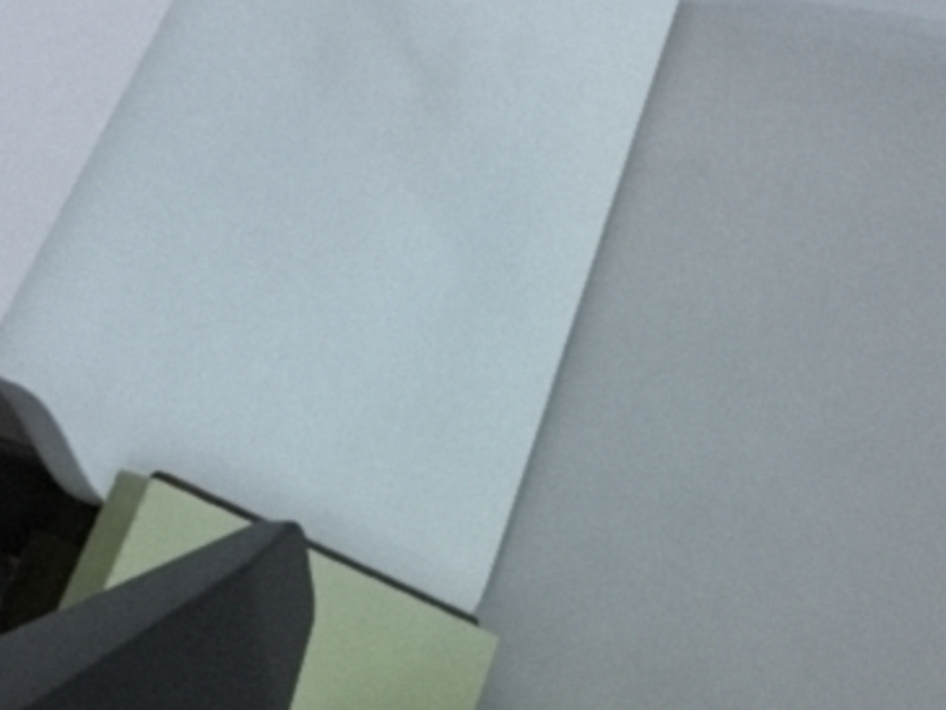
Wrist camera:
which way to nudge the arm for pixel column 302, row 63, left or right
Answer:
left
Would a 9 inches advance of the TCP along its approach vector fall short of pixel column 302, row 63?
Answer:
yes
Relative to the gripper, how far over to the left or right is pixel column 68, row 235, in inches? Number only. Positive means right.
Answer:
-8
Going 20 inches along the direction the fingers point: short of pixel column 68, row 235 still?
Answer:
no
